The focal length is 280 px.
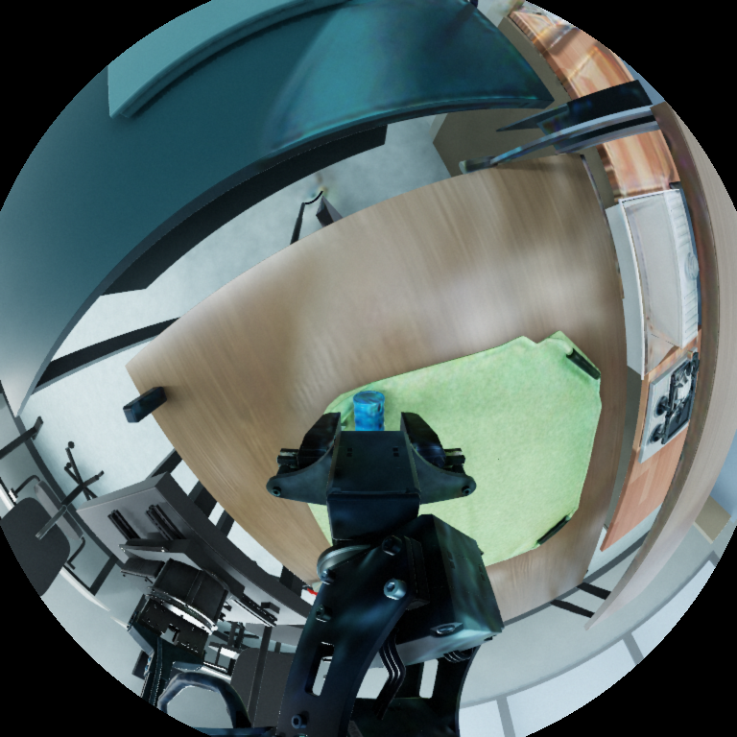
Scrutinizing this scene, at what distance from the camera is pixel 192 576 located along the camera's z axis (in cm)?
23.2

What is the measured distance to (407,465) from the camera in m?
0.085

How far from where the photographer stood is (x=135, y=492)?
11.06 inches

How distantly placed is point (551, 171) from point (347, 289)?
0.646 ft

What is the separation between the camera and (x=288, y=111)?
127mm

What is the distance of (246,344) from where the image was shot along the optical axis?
7.56 inches

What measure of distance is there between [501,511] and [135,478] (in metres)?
1.918

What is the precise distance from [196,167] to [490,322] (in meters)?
0.251

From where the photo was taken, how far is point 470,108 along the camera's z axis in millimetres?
137

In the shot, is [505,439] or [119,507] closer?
[505,439]

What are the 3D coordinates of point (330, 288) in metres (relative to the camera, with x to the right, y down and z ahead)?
(-0.026, -0.054, 0.181)

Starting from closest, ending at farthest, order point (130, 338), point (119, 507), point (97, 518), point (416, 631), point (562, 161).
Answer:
point (416, 631)
point (562, 161)
point (119, 507)
point (97, 518)
point (130, 338)

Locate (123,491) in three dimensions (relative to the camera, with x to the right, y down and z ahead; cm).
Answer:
(-42.4, 21.3, 30.8)

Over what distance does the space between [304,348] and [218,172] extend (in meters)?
0.148

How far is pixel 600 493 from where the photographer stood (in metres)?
0.260

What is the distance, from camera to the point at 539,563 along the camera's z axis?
1.001 ft

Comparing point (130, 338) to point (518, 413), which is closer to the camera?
point (518, 413)
